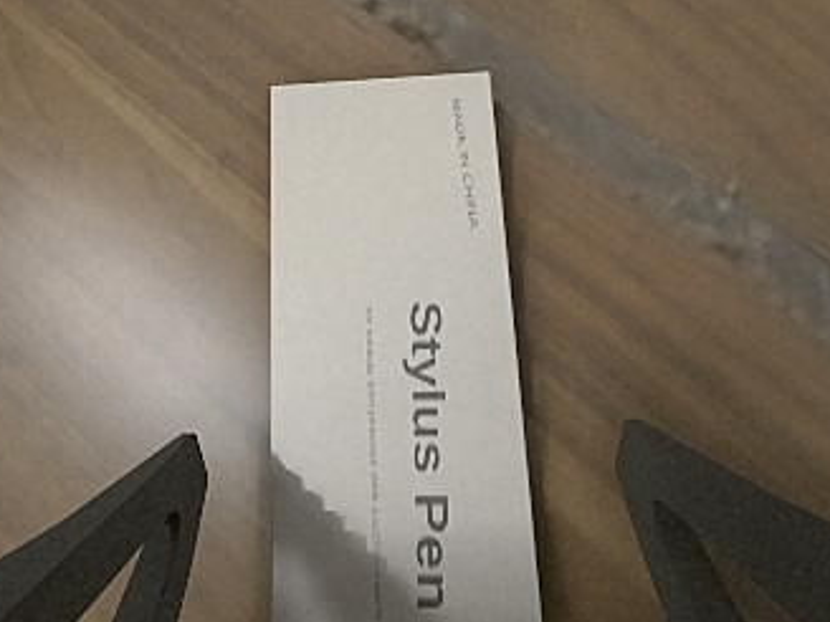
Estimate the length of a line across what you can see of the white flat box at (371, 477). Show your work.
Physical size ≈ 5.8 cm
Edge pixels: (270, 477), (528, 477)
Apparent size = 528 − 270 = 258 px
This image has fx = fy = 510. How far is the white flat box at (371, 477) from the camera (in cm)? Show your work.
Depth = focal length × physical size / apparent size = 510 × 5.8 / 258 = 11.5 cm
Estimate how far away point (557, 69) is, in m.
0.149
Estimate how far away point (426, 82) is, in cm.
13.5
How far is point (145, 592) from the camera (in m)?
0.090
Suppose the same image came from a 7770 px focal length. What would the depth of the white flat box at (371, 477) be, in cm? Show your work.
Depth = focal length × physical size / apparent size = 7770 × 5.8 / 258 = 174.7 cm
